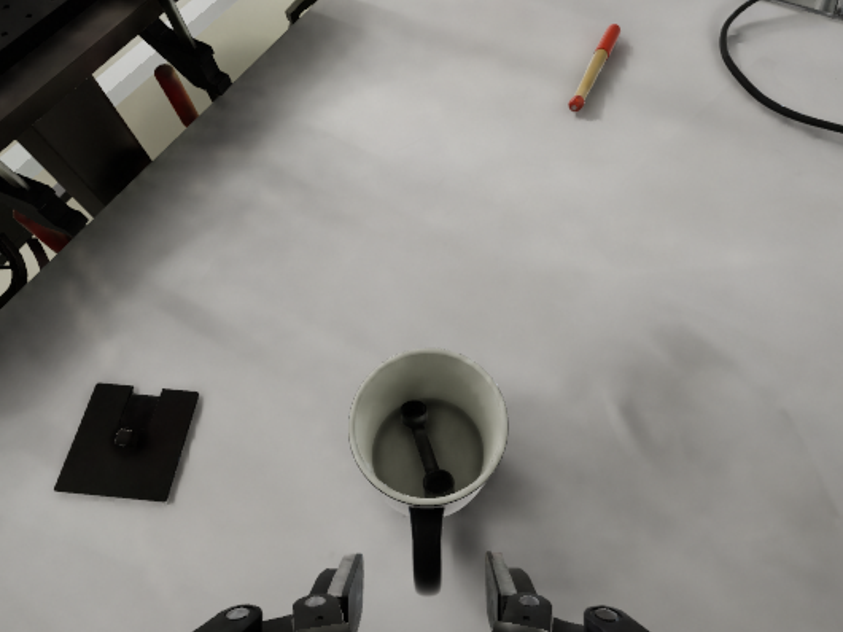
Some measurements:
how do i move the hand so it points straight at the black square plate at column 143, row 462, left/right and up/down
19.4 cm to the left, 1.2 cm up
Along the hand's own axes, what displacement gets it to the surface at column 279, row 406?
10.7 cm to the left, 4.8 cm up, 16.9 cm forward
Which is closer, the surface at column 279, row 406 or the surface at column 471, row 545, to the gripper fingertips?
the surface at column 471, row 545
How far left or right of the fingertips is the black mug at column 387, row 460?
2.6 cm to the left
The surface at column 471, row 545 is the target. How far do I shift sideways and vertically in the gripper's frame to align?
3.0 cm to the right, 3.8 cm down
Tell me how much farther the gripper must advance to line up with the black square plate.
15.2 cm
